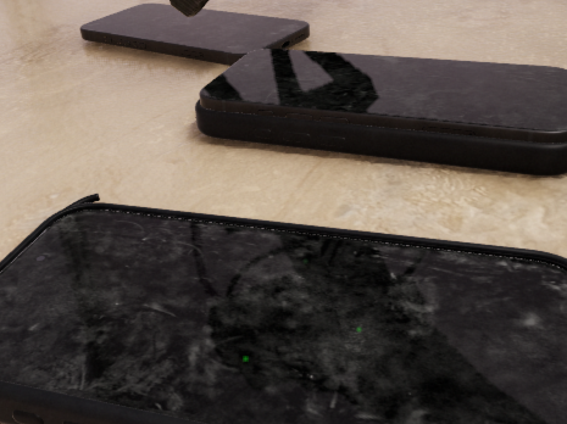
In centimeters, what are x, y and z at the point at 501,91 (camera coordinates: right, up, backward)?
(8.5, 4.7, -24.9)

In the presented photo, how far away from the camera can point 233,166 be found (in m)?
0.24

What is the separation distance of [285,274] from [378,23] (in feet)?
0.97

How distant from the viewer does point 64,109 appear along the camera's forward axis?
0.31 meters

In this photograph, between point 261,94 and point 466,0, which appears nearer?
point 261,94

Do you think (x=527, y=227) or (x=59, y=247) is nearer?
(x=59, y=247)

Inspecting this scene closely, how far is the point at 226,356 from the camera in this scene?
13.6 centimetres

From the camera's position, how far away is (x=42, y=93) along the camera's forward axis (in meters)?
0.33

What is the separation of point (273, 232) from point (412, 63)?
14.0 cm

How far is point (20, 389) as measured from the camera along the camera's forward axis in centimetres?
12.8

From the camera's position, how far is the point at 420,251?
16.8cm

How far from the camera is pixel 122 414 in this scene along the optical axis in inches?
4.80

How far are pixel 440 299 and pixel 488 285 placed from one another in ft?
0.04

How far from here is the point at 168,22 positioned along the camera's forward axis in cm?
41.1

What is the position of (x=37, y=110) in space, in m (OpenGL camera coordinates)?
(-0.124, 0.051, -0.312)

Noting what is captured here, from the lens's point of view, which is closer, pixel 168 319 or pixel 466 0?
pixel 168 319

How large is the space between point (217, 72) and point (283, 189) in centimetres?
14.4
